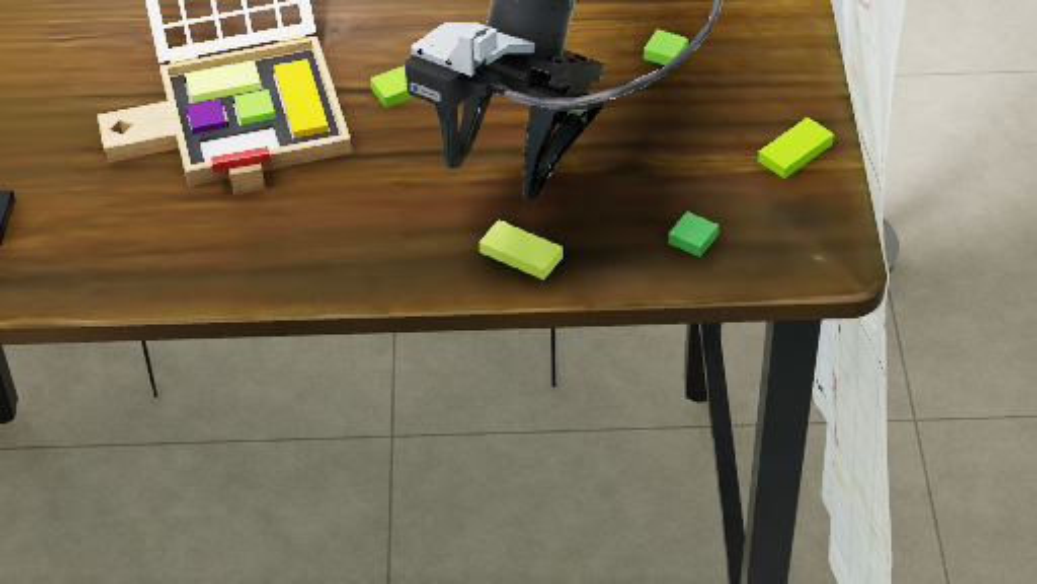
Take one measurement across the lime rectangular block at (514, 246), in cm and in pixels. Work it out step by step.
True span ≈ 5.8 cm
Endpoints: (486, 234), (556, 265)
Apparent span = sqrt((556 - 486)^2 + (265 - 234)^2) = 77 px
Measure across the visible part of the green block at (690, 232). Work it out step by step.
True span ≈ 3.0 cm
Endpoints: (674, 225), (712, 242)
Apparent span = sqrt((712 - 674)^2 + (242 - 225)^2) = 42 px
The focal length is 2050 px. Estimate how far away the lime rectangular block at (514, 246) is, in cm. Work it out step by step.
Depth = focal length * true span / apparent span = 2050 * 5.8 / 77 = 154.4 cm
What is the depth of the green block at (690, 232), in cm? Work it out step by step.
Depth = focal length * true span / apparent span = 2050 * 3.0 / 42 = 146.4 cm
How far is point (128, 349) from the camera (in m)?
2.45
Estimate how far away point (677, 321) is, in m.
1.48
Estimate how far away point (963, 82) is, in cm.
275.2
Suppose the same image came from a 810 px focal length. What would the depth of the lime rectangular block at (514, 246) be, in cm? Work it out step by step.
Depth = focal length * true span / apparent span = 810 * 5.8 / 77 = 61.0 cm
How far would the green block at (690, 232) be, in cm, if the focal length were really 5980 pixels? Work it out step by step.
Depth = focal length * true span / apparent span = 5980 * 3.0 / 42 = 427.1 cm
